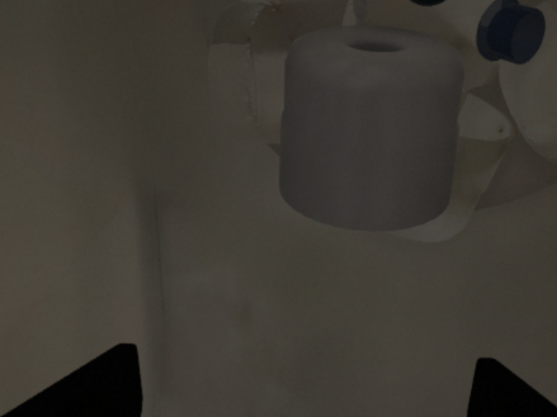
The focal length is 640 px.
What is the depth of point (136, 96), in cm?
23.0
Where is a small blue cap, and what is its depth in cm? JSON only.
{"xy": [523, 37], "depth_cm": 23.2}
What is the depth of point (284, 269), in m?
0.25
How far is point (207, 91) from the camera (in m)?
0.29
